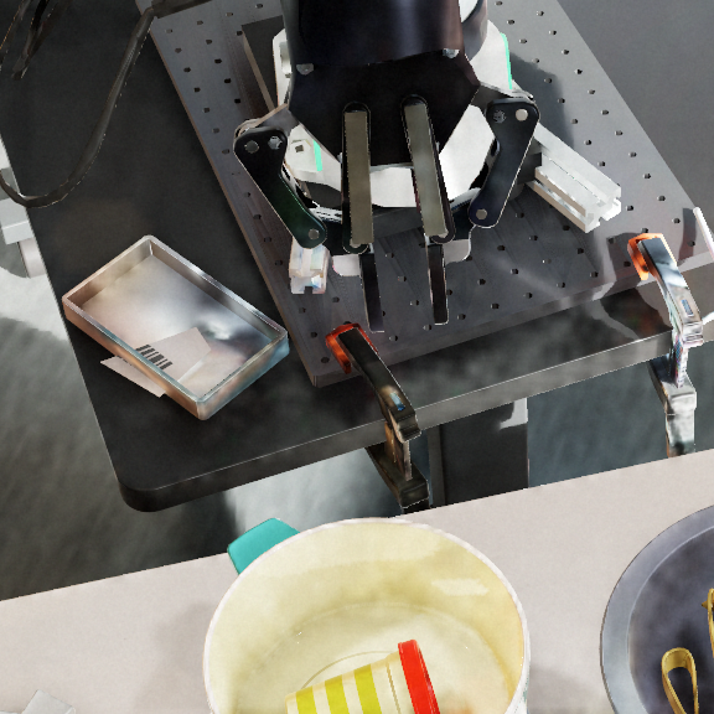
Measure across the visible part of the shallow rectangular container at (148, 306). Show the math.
Physical span ≈ 9.6 cm
Edge pixels: (135, 382), (209, 276)
Apparent span = √((209 - 135)² + (382 - 276)²) = 129 px
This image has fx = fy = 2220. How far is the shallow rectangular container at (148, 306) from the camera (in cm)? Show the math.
Distance from the camera = focal length × physical span / apparent span = 2220 × 9.6 / 129 = 165.2 cm
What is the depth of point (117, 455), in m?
1.50
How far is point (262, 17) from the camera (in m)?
1.78
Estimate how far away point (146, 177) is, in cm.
168.1
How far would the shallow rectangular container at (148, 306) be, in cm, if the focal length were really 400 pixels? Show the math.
Distance from the camera = focal length × physical span / apparent span = 400 × 9.6 / 129 = 29.8 cm
